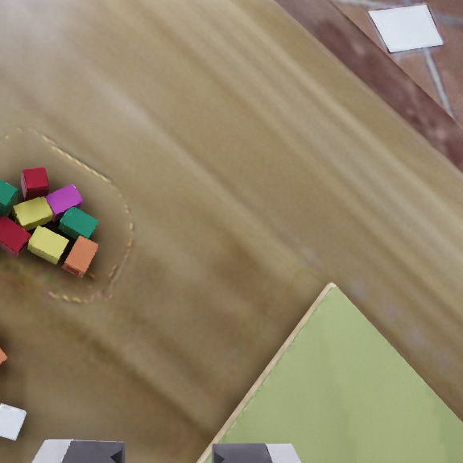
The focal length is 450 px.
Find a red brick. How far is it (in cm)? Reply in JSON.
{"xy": [10, 237], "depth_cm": 14.5}
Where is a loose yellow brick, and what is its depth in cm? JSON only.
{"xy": [27, 213], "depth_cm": 14.9}
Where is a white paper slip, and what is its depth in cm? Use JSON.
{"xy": [403, 30], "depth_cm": 108.3}
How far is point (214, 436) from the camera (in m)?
0.16
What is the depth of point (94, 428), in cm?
14.4
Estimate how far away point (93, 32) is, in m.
0.19
